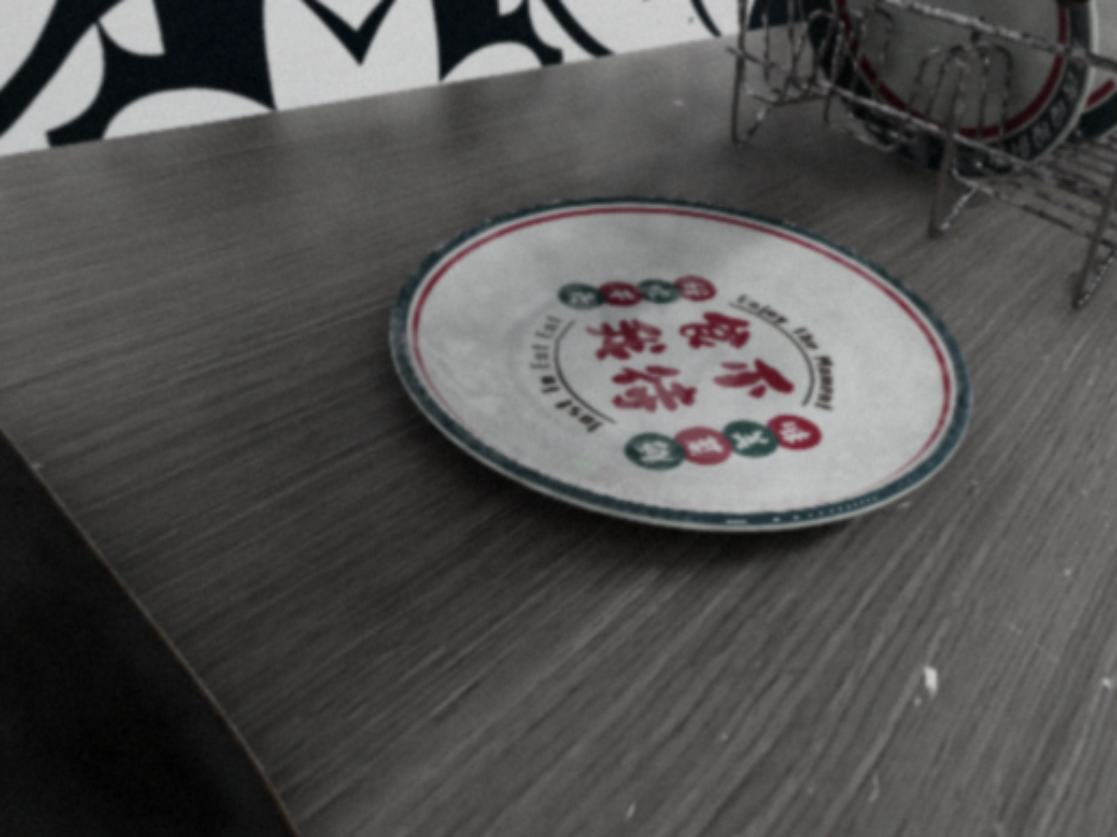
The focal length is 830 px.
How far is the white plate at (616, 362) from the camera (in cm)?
27.5
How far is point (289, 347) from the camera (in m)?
0.29
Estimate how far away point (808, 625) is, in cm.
22.0
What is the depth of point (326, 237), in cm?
36.3
